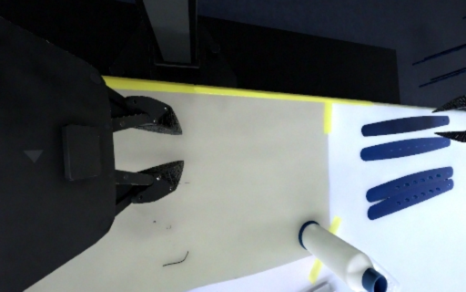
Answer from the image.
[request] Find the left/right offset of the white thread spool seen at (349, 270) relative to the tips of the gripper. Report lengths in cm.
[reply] That's 23.7 cm to the right.
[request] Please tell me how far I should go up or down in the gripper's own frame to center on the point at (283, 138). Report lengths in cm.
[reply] Go 1.7 cm up.
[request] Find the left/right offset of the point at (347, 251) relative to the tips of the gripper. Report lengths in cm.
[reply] That's 24.5 cm to the right.
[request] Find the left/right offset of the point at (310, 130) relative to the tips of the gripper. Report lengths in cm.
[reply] That's 23.3 cm to the right.
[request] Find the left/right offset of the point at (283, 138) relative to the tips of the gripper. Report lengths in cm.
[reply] That's 17.0 cm to the right.
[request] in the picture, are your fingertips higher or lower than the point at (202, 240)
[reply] In the picture, the fingertips appear higher than the point at (202, 240).
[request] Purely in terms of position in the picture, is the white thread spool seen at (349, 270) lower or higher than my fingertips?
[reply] In the picture, the white thread spool seen at (349, 270) appears lower than the fingertips.
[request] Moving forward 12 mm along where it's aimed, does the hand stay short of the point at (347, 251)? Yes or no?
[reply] Yes
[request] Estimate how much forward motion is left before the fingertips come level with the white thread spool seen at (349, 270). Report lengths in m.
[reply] About 0.010 m along the axis.
